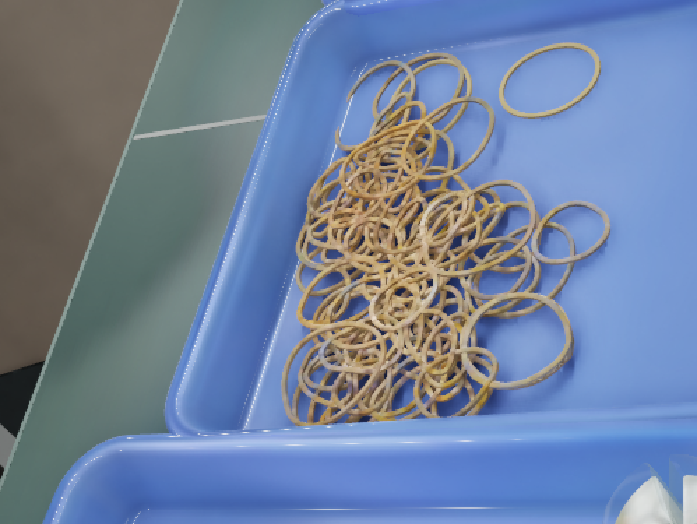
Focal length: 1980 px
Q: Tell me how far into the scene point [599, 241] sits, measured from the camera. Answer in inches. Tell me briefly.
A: Roughly 31.0 inches from the viewpoint.
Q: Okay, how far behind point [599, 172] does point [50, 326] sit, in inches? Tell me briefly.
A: Roughly 32.7 inches.
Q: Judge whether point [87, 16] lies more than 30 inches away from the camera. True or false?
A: true
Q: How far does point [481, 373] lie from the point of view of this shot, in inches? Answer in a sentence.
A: The depth is 30.2 inches.
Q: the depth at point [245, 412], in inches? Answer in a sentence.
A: Point [245, 412] sits about 32.6 inches away.
